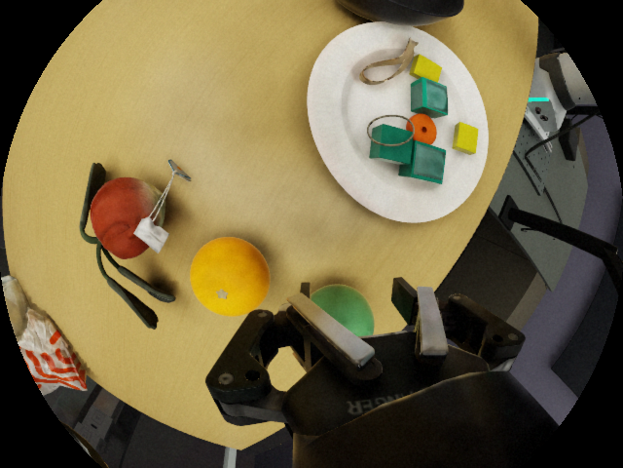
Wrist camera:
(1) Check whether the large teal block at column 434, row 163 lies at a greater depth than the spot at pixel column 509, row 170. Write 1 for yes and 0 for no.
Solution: 0
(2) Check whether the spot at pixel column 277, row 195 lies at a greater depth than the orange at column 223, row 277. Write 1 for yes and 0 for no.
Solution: 1
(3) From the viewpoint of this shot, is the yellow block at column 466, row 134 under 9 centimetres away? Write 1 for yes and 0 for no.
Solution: 0
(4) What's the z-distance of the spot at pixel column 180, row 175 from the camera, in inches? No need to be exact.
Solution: 7 inches
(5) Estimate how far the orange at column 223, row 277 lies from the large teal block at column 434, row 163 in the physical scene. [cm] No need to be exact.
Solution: 22 centimetres
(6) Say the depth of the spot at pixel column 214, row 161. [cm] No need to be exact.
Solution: 19 centimetres
